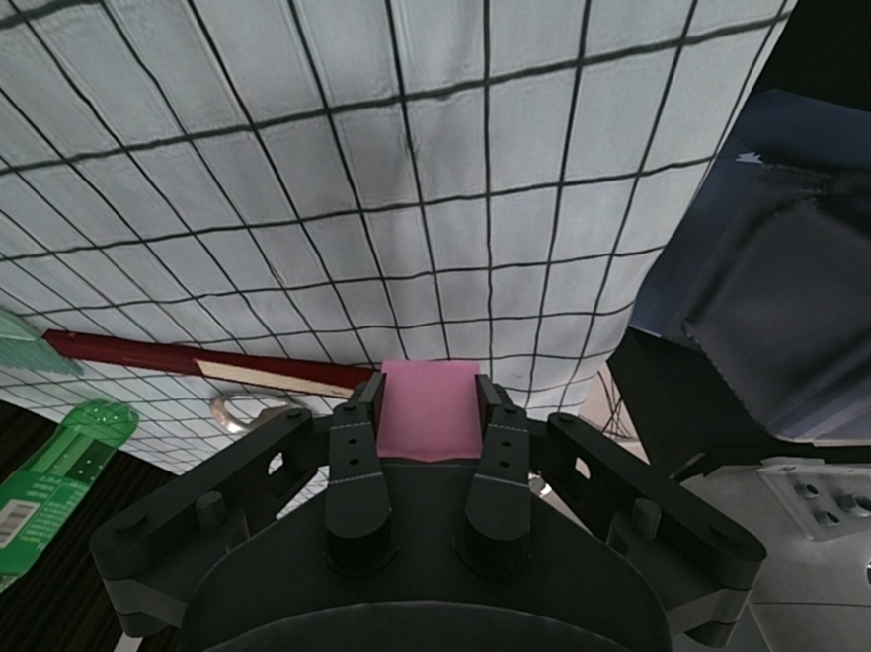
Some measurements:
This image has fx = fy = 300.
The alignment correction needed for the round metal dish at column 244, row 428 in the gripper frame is 25.4 centimeters to the left and 15.2 centimeters down.
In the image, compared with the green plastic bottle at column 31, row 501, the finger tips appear higher.
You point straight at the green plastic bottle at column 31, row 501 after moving 38.9 centimeters to the left and 15.9 centimeters down.
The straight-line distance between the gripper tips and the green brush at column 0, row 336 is 41.5 centimeters.
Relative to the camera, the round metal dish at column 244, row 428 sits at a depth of 40.4 centimeters.
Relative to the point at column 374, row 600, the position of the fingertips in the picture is higher.
